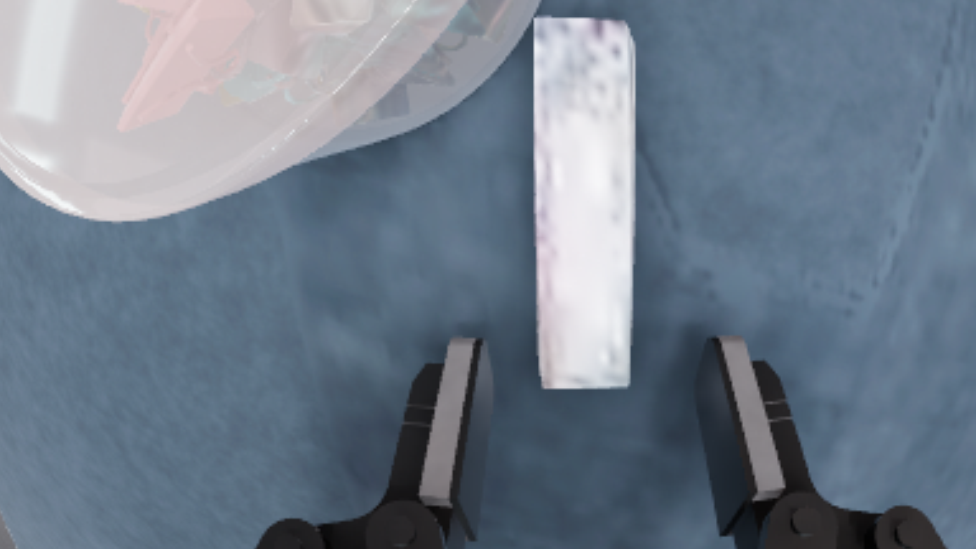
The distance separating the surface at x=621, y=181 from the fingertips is 4.2 cm.
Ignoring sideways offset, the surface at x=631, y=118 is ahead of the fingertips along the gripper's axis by 3.2 cm.
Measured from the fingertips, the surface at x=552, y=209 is 3.7 cm away.
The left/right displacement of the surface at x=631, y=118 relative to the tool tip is 0.7 cm to the right.
